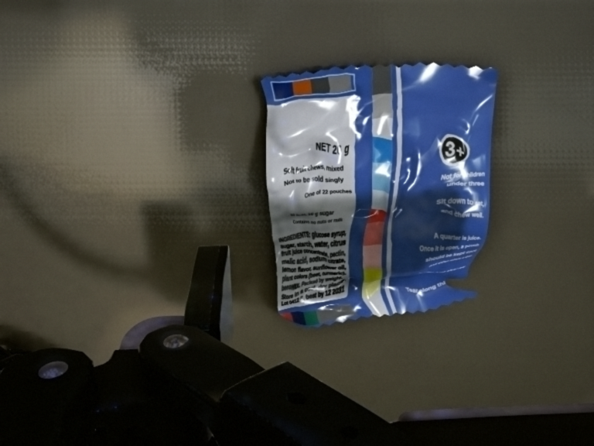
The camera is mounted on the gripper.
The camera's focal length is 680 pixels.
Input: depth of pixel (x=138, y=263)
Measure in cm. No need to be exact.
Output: The depth is 22 cm.
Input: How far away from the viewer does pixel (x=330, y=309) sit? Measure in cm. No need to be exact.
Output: Estimated at 22 cm.
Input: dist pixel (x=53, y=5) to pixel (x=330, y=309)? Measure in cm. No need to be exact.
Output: Approximately 12 cm.
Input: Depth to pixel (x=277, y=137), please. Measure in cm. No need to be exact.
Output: Close to 20 cm.
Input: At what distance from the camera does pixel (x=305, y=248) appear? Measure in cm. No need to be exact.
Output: About 21 cm.
